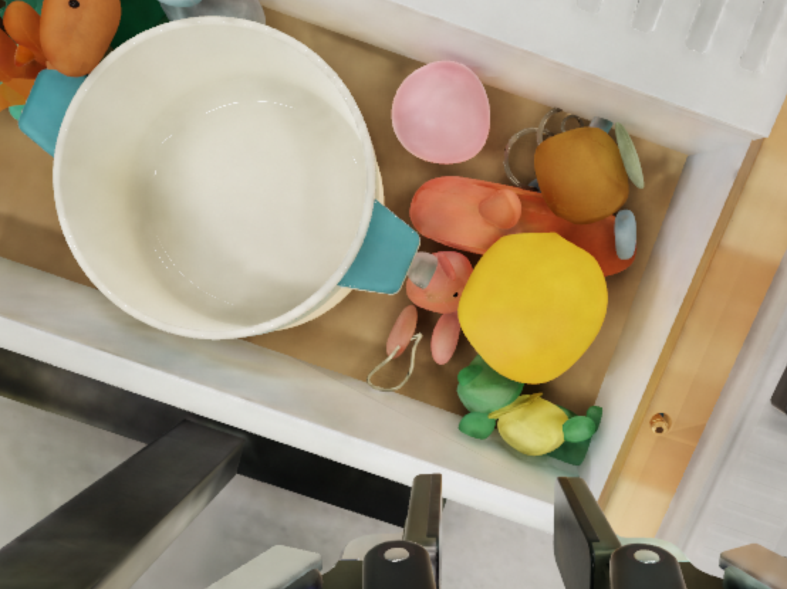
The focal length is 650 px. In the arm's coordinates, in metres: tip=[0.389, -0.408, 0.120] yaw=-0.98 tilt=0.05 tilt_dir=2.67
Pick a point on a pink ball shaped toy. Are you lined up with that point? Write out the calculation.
Pink ball shaped toy: at (446, 108)
Where the gripper would land: (498, 378)
Gap right in the image ≈ -0.022 m
Gap up in the image ≈ 0.113 m
Image right, in the arm's axes = (cos(yaw), sin(yaw)) = (cos(-0.98), sin(-0.98)) = (0.557, -0.830)
Image up, in the arm's axes = (-sin(yaw), cos(yaw)) = (0.830, 0.557)
Move = gap right × image right + gap up × image up = -0.022 × (0.557, -0.830) + 0.113 × (0.830, 0.557) = (0.082, 0.081) m
Goal = tip + move = (0.389, -0.408) + (0.082, 0.081) = (0.471, -0.327) m
Distance to move = √(0.082² + 0.081²) = 0.115 m
Lined up (within 0.02 m)? 0.115 ≥ 0.02, so no
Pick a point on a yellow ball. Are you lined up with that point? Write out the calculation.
Yellow ball: at (523, 280)
Where the gripper would land: (498, 378)
Gap right in the image ≈ 0.010 m
Gap up in the image ≈ 0.047 m
Image right, in the arm's axes = (cos(yaw), sin(yaw)) = (cos(-0.98), sin(-0.98)) = (0.557, -0.830)
Image up, in the arm's axes = (-sin(yaw), cos(yaw)) = (0.830, 0.557)
Move = gap right × image right + gap up × image up = 0.010 × (0.557, -0.830) + 0.047 × (0.830, 0.557) = (0.045, 0.018) m
Goal = tip + move = (0.389, -0.408) + (0.045, 0.018) = (0.434, -0.390) m
Distance to move = √(0.045² + 0.018²) = 0.048 m
Lined up (within 0.02 m)? 0.048 ≥ 0.02, so no
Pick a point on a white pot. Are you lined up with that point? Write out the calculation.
White pot: at (189, 239)
Where the gripper would land: (498, 378)
Gap right in the image ≈ -0.145 m
Gap up in the image ≈ 0.060 m
Image right, in the arm's axes = (cos(yaw), sin(yaw)) = (cos(-0.98), sin(-0.98)) = (0.557, -0.830)
Image up, in the arm's axes = (-sin(yaw), cos(yaw)) = (0.830, 0.557)
Move = gap right × image right + gap up × image up = -0.145 × (0.557, -0.830) + 0.060 × (0.830, 0.557) = (-0.031, 0.154) m
Goal = tip + move = (0.389, -0.408) + (-0.031, 0.154) = (0.358, -0.254) m
Distance to move = √((-0.031)² + 0.154²) = 0.157 m
Lined up (within 0.02 m)? 0.157 ≥ 0.02, so no
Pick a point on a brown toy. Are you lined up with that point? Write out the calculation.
Brown toy: at (591, 159)
Where the gripper would land: (498, 378)
Gap right in the image ≈ 0.037 m
Gap up in the image ≈ 0.093 m
Image right, in the arm's axes = (cos(yaw), sin(yaw)) = (cos(-0.98), sin(-0.98)) = (0.557, -0.830)
Image up, in the arm's axes = (-sin(yaw), cos(yaw)) = (0.830, 0.557)
Move = gap right × image right + gap up × image up = 0.037 × (0.557, -0.830) + 0.093 × (0.830, 0.557) = (0.098, 0.021) m
Goal = tip + move = (0.389, -0.408) + (0.098, 0.021) = (0.487, -0.387) m
Distance to move = √(0.098² + 0.021²) = 0.100 m
Lined up (within 0.02 m)? 0.100 ≥ 0.02, so no
